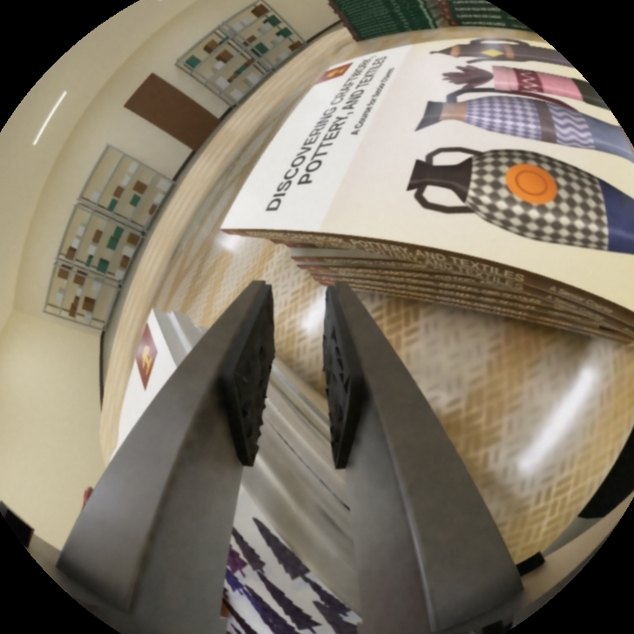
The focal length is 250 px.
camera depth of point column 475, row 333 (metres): 0.145
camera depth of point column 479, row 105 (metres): 0.069
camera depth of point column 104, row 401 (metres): 0.693
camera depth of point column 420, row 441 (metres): 0.022
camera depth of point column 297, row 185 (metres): 0.118
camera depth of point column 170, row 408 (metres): 0.024
